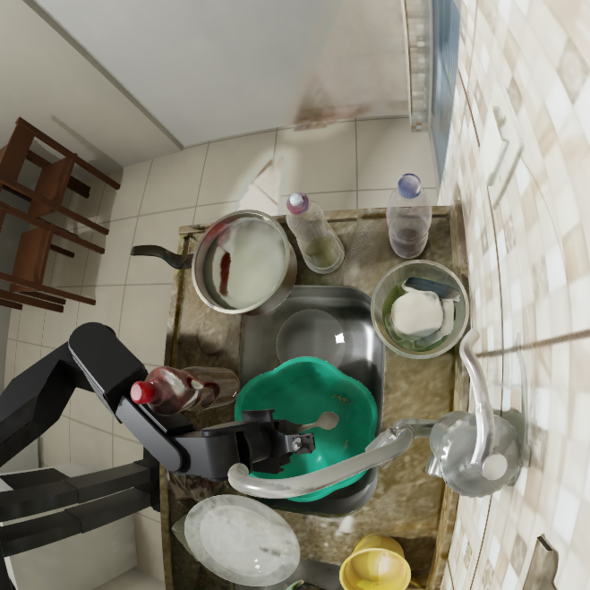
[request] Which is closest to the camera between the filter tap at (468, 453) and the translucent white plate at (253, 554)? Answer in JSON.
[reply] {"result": "filter tap"}
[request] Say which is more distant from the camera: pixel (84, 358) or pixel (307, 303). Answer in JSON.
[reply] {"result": "pixel (307, 303)"}
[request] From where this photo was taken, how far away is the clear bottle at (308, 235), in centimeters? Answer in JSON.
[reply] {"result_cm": 46.3}
